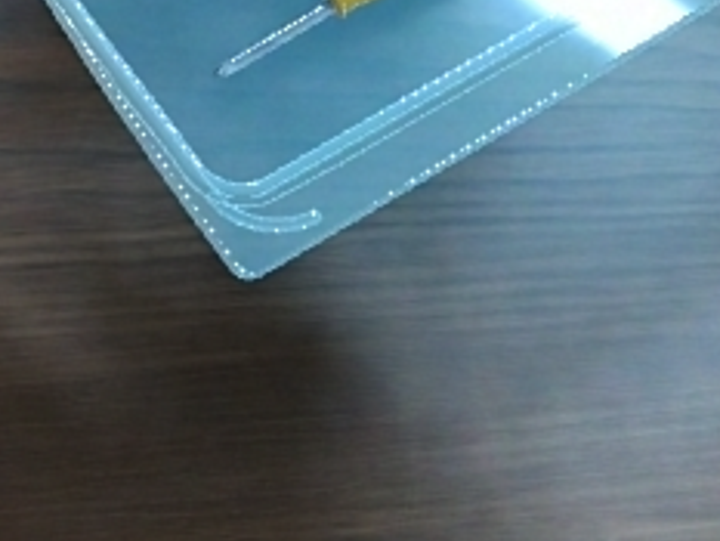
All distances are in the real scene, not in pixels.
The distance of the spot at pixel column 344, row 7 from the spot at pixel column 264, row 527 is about 17.7 cm.
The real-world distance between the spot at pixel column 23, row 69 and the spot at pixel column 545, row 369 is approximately 20.3 cm.
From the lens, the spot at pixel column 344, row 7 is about 65.6 cm away.
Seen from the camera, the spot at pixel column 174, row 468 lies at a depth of 61.4 cm.
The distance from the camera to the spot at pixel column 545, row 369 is 63.0 cm.
